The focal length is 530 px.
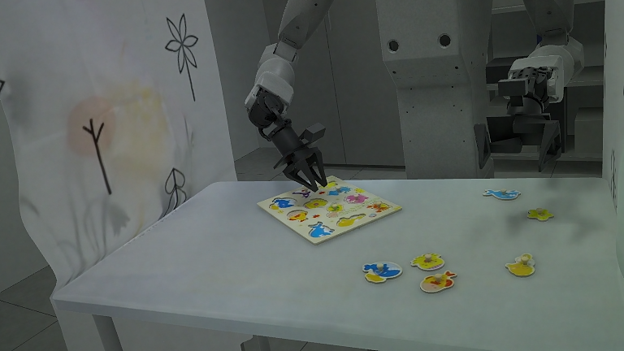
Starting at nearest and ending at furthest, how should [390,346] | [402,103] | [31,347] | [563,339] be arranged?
1. [563,339]
2. [390,346]
3. [402,103]
4. [31,347]

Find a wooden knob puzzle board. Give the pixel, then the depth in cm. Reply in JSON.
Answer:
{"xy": [314, 231], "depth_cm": 109.2}

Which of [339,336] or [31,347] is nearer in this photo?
[339,336]

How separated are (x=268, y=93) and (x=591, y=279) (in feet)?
2.44

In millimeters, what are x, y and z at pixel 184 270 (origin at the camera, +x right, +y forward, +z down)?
(-251, 1034, 185)

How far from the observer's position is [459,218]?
41.31 inches

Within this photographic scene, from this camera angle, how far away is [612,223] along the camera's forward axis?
0.93 meters

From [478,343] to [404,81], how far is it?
73.5 cm

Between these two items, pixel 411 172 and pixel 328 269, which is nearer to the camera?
pixel 328 269

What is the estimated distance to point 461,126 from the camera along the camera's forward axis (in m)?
1.26

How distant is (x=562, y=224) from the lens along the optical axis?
957 mm

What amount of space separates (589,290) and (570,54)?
0.69 metres

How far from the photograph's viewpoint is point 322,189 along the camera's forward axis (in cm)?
129.5

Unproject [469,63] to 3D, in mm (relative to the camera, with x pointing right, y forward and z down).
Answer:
(358, 1203, -254)

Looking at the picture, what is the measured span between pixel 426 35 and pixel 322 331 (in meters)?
0.70

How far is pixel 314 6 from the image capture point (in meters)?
1.42

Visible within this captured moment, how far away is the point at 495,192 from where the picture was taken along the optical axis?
1.12 metres

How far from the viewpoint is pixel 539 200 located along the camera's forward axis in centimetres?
106.6
